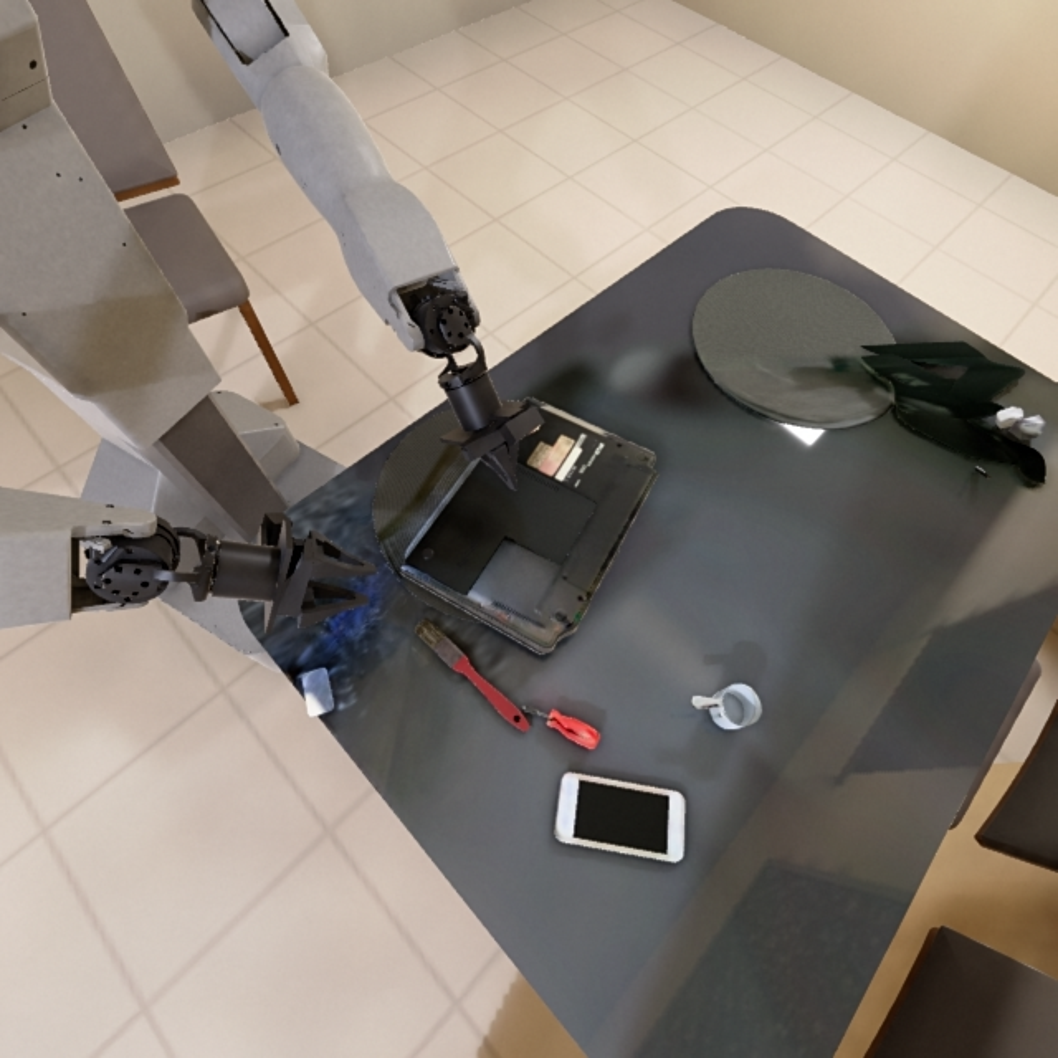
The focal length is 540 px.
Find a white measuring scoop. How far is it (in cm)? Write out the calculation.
Location: (748, 711)
Opposite edges: (722, 689), (734, 728)
Apparent span = √((734 - 722)² + (728 - 689)²) = 41 px
True span ≈ 4.7 cm
Depth = focal length · true span / apparent span = 540 · 4.7 / 41 = 61.9 cm
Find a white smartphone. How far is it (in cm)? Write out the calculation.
Location: (594, 802)
Opposite edges: (557, 805), (684, 828)
Apparent span = √((684 - 557)² + (828 - 805)²) = 129 px
True span ≈ 14.8 cm
Depth = focal length · true span / apparent span = 540 · 14.8 / 129 = 62.0 cm
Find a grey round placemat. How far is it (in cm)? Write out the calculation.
Location: (792, 357)
Opposite edges: (696, 349), (865, 349)
Apparent span = 865 - 696 = 169 px
True span ≈ 31.7 cm
Depth = focal length · true span / apparent span = 540 · 31.7 / 169 = 101.3 cm
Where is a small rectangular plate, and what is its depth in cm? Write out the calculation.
Location: (314, 681)
Opposite edges: (313, 671), (321, 713)
Apparent span = √((321 - 313)² + (713 - 671)²) = 43 px
True span ≈ 5.3 cm
Depth = focal length · true span / apparent span = 540 · 5.3 / 43 = 66.6 cm
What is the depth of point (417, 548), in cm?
72.5
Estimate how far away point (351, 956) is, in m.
1.174
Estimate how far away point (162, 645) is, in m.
1.433
